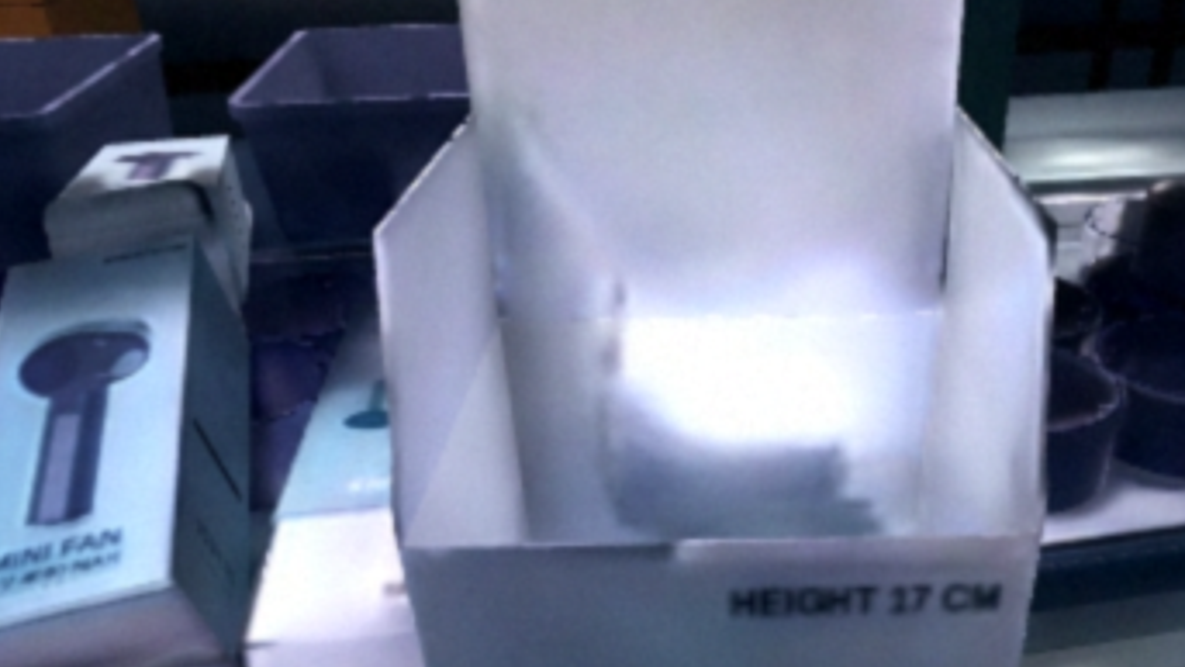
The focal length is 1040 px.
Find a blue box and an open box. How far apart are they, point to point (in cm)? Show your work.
Blue box: at (146, 537), depth ≈ 31.7 cm
Open box: at (716, 565), depth ≈ 11.3 cm
Offset in the image plane ≈ 18.0 cm
Depth offset = 31.7 - 11.3 = 20.4 cm
Distance = sqrt(offset in the image plane^2 + depth offset^2) = sqrt(18.0^2 + 20.4^2) = 27.2 cm
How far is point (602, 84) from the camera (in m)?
0.146
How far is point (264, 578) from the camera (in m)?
0.323
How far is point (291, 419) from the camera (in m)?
0.446
